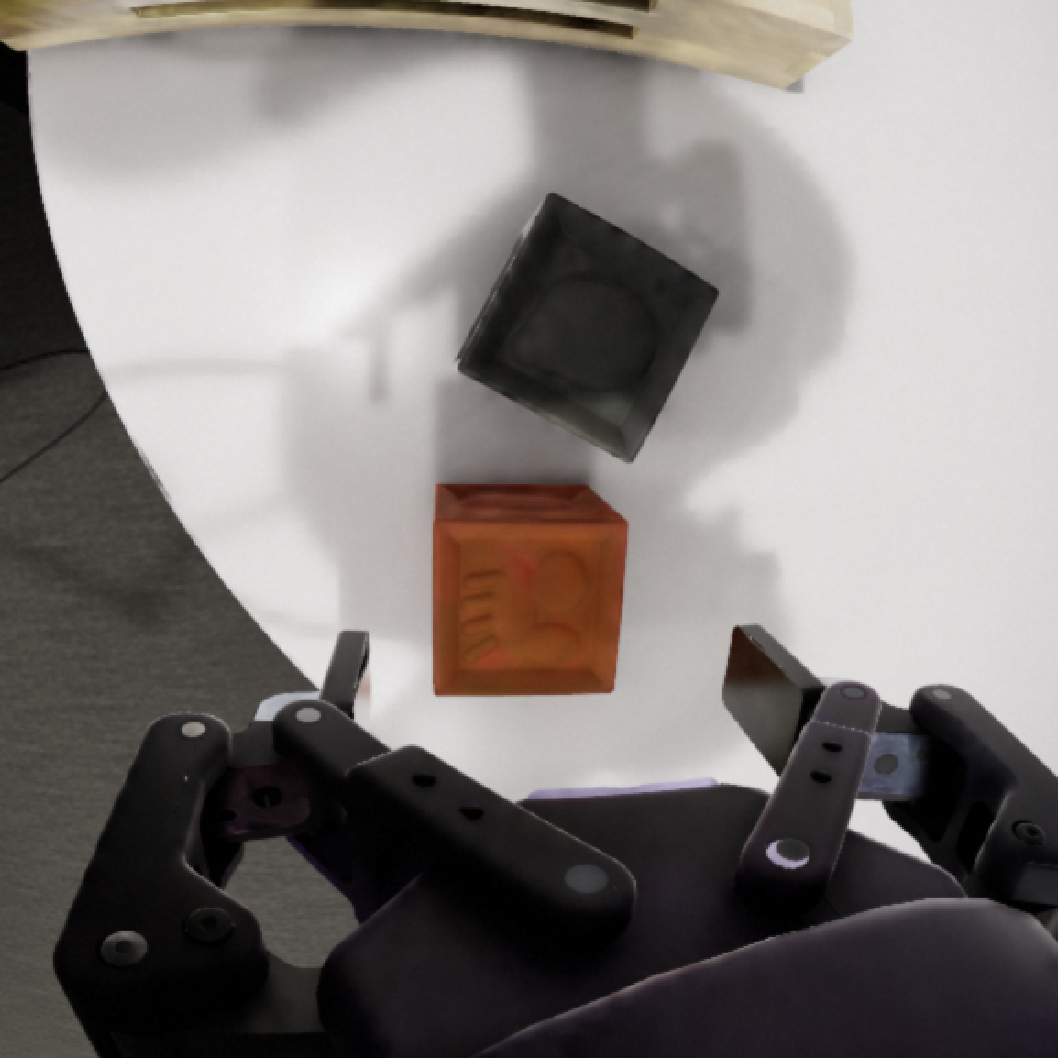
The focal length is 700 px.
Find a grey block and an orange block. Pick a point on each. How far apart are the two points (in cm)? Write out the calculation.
Grey block: pixel (549, 347), depth ≈ 17.7 cm
Orange block: pixel (501, 596), depth ≈ 19.3 cm
Gap in the image plane ≈ 6.8 cm
Depth gap = 19.3 − 17.7 = 1.6 cm
Distance = √(gap in the image plane² + depth gap²) = √(6.8² + 1.6²) = 7.0 cm
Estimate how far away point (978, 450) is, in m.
0.237
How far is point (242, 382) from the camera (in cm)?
23.3
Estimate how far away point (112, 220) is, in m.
0.221
